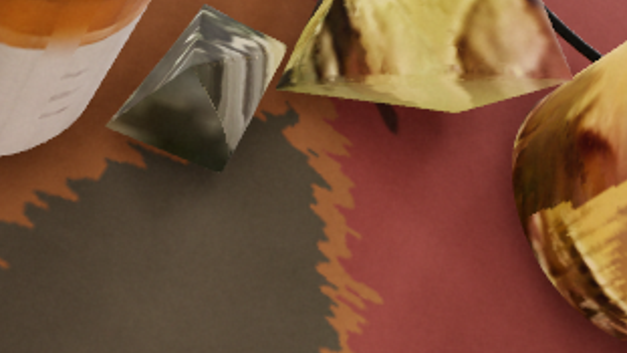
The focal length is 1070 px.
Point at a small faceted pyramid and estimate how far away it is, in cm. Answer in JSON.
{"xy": [188, 89], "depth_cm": 21.3}
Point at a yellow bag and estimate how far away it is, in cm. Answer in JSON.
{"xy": [442, 43], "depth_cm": 24.5}
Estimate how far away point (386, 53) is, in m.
0.25
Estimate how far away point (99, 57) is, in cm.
19.3
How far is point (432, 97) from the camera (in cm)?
25.9
